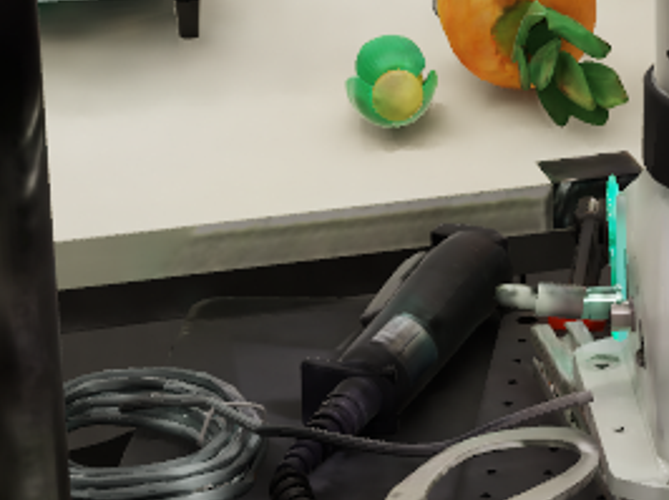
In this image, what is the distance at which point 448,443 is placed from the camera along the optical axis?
1.824 m

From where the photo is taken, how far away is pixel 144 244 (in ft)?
6.811

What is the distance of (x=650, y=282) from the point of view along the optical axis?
1.769m

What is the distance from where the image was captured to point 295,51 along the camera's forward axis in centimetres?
232.7

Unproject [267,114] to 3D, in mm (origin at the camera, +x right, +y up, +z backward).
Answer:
(-36, 73, -2230)

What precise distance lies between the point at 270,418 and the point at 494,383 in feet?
0.348

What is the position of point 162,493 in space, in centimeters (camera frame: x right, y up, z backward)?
(-7.7, -10.9, -185.2)

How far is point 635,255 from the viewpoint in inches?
71.11

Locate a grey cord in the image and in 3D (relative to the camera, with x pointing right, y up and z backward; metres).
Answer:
(330,440), at (-0.002, -0.085, -1.850)

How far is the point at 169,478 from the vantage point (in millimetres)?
1854

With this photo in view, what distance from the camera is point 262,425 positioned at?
1.868 metres

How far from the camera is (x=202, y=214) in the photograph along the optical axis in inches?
82.34

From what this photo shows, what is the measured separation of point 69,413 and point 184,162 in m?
0.262
